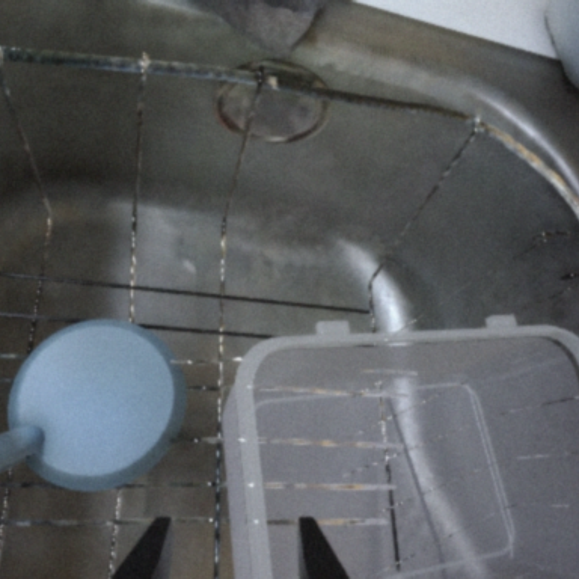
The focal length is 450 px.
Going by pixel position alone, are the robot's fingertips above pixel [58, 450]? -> no
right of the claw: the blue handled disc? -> no
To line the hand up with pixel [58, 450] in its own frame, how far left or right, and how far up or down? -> left: 0.083 m, then down: 0.033 m
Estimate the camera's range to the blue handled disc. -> ~0.211 m
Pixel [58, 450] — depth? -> ~0.202 m
